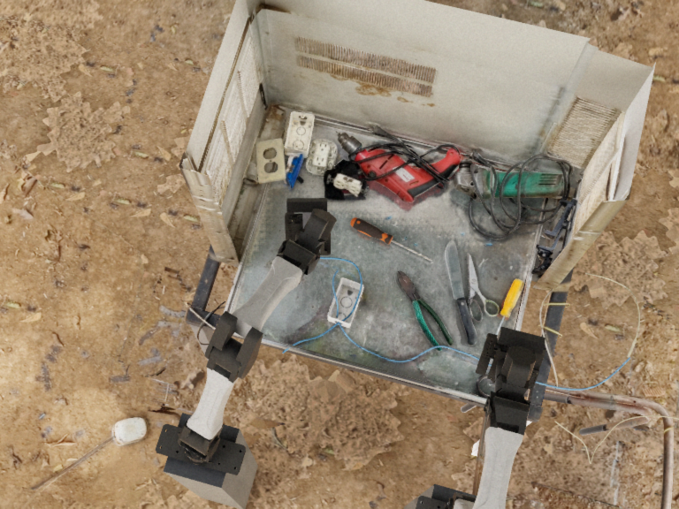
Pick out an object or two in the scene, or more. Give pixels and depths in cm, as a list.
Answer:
- cream cover plate [278,147]: 247.8 cm
- white outlet [323,148]: 248.7 cm
- black handled knife [448,252]: 242.2 cm
- red drill [408,184]: 242.7 cm
- green angle grinder [524,185]: 239.6 cm
- green handled pliers [407,285]: 238.5 cm

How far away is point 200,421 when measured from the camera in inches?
82.45

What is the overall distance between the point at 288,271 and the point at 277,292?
0.06 meters

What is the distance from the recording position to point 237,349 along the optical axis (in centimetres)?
197.7

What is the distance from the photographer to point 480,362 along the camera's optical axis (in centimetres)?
204.8

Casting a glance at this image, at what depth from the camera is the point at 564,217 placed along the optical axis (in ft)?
7.90

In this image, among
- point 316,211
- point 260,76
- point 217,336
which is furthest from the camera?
point 260,76

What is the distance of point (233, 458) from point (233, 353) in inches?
15.20

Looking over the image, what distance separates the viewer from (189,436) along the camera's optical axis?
83.94 inches

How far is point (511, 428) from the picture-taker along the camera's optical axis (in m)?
1.86

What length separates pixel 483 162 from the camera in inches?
95.82

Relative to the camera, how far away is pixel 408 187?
7.965ft

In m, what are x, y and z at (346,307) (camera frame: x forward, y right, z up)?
(2.378, 0.016, -0.130)

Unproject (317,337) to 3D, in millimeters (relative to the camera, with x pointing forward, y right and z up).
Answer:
(2344, -52, -198)

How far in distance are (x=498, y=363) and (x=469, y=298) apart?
402mm

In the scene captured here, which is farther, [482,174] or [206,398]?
[482,174]

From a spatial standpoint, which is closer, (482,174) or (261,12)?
(261,12)

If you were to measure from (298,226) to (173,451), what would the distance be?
1.937 ft
